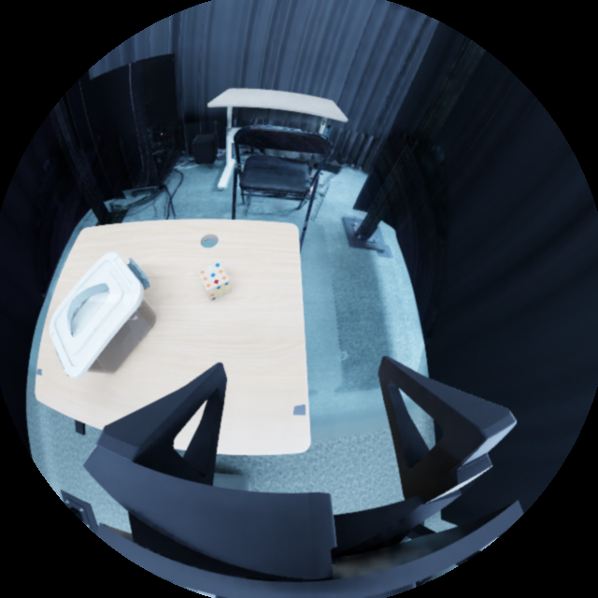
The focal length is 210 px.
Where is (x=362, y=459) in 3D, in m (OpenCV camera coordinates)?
(0.327, 0.830, 0.862)

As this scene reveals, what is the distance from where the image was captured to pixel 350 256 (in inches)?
54.98

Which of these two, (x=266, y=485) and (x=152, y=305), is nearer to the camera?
(x=152, y=305)

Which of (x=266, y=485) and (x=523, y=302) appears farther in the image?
(x=266, y=485)

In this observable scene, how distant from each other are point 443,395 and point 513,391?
93.7 centimetres

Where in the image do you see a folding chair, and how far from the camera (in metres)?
[256, 175], 0.936 metres

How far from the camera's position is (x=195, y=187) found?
1430 millimetres

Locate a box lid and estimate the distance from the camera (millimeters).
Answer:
(119, 290), 295 millimeters

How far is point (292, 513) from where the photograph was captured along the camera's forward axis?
0.094 feet

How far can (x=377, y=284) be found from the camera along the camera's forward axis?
1.341m

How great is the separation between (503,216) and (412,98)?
0.708 m

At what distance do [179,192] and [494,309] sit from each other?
211.2 cm

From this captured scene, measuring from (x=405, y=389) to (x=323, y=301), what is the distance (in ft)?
3.710

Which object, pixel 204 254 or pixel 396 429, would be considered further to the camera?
pixel 204 254

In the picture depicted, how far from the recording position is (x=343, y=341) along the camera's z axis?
112.8 centimetres

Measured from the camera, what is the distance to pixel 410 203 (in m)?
1.175

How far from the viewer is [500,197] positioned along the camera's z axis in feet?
1.808

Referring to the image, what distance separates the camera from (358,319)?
120.5cm

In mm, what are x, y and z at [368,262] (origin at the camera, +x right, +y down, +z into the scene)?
(479, -254, 1410)
